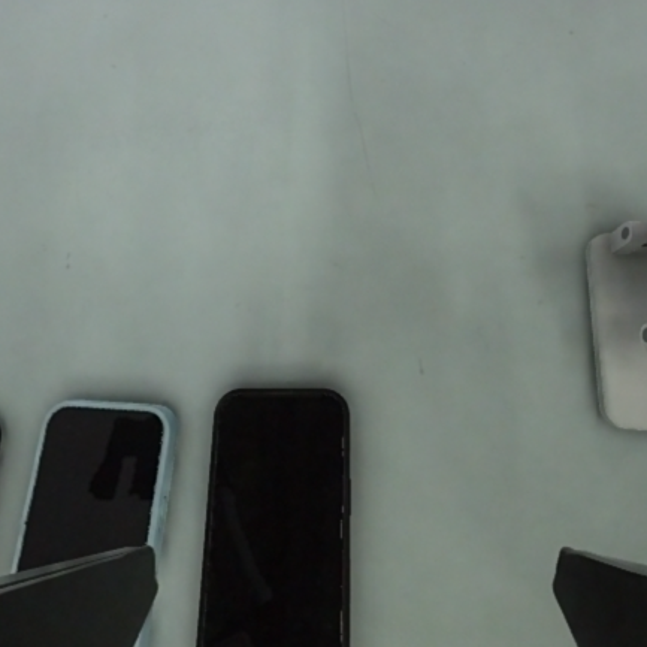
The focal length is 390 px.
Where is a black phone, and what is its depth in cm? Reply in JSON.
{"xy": [274, 454], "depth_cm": 21.2}
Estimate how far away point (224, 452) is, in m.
0.214
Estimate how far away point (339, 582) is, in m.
0.196
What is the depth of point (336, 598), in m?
0.194
